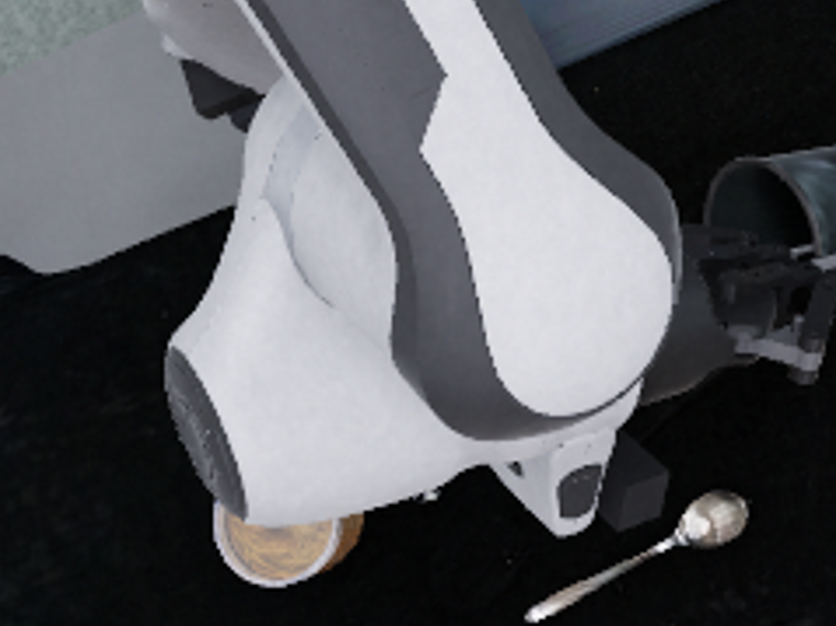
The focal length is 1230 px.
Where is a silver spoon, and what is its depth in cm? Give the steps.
Location: (718, 505)
Edges: (528, 612), (744, 504)
Apparent span = √((744 − 528)² + (612 − 504)²) = 241 px
Actual span ≈ 16.1 cm
Depth = focal length × actual span ÷ apparent span = 1230 × 16.1 ÷ 241 = 82.2 cm
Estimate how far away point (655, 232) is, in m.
0.367
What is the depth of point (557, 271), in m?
0.344
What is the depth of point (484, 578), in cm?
83.1
